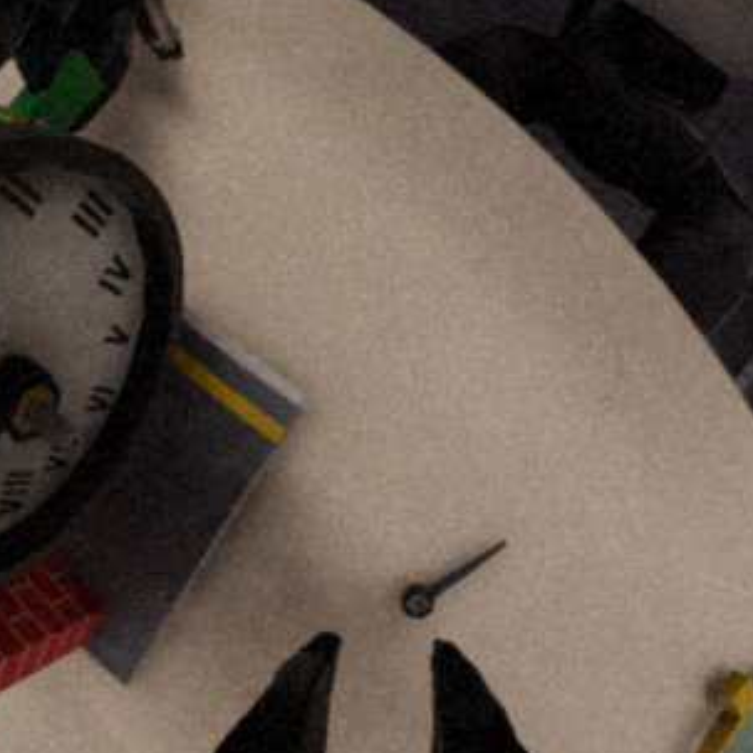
How far must the arm move sideways so the gripper is aligned with the glass seen at (736,699) in centimetres? A rough figure will do.
Measured sideways from the fingers, the position of the glass seen at (736,699) is 15 cm right.
how much do we translate the arm in the plane perpendicular to the gripper's axis to target point (578,504)
(in centimetres) A rough figure will do.
The gripper is lined up with point (578,504) once it moves 7 cm right and 0 cm up.
Is point (687,18) leftwards compared to the claw? Return a boolean.
False
Distance and direction, both horizontal and vertical, from the gripper's aim to point (647,650) in centimetres? A rough figure will do.
In the plane perpendicular to the gripper's axis, the tool must move to align with point (647,650) by 11 cm right and 7 cm down.
Does the robot need to move its hand up or down, as its camera sees things, to point at point (687,18)?
To aim directly at point (687,18), the end effector must shift, in its own camera frame, up.
find the forward offset of point (578,504) from the fingertips along the gripper's axis
(in centimetres) A rough figure will do.
To be level with point (578,504), the gripper must still advance 7 cm.
